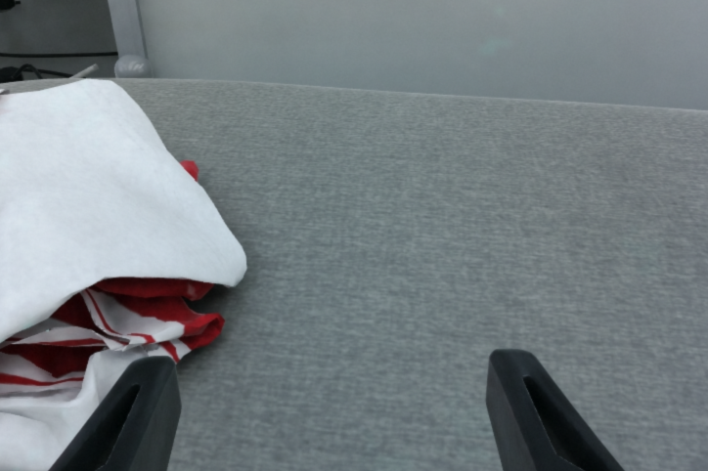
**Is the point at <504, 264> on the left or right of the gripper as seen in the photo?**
Right

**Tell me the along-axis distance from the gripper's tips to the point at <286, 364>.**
0.127 m

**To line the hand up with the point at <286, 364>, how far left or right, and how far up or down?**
Left 0.018 m, then down 0.103 m

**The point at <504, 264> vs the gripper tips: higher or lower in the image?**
Higher

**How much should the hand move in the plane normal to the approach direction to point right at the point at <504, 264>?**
Right 0.064 m, then down 0.094 m

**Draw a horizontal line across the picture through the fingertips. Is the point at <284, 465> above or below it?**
Below

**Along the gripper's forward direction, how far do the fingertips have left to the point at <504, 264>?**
0.174 m

